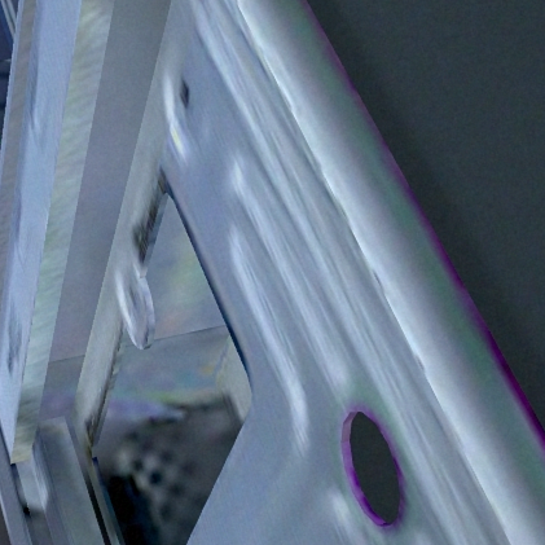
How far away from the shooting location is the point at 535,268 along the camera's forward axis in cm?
9.0

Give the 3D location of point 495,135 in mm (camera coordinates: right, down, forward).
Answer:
(18, -11, 91)

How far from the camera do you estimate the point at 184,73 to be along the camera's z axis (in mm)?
138

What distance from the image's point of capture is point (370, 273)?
104mm

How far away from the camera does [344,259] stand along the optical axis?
10.8 cm

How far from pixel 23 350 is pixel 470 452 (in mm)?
114

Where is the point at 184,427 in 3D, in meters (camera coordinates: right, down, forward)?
(-0.018, 0.032, 0.236)

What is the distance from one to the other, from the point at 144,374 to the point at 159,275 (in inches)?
1.09

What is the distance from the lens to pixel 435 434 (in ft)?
0.33

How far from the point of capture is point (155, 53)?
6.53 inches

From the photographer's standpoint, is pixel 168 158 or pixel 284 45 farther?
pixel 168 158

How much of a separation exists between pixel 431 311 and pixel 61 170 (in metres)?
0.07

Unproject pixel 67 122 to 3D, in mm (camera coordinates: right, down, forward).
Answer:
(-26, -19, 143)

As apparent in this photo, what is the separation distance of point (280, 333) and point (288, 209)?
0.01 metres

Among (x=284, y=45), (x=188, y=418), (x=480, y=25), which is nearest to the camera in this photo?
(x=480, y=25)

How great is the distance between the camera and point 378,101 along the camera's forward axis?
10.8 centimetres

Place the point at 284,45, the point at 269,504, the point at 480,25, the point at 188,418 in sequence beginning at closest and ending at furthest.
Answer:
the point at 480,25, the point at 284,45, the point at 269,504, the point at 188,418

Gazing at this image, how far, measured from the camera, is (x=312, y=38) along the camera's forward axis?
10.8cm

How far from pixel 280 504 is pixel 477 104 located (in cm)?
6.1

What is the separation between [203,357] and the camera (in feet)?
0.81

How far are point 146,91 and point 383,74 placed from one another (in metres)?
0.07

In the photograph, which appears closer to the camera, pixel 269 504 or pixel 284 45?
pixel 284 45
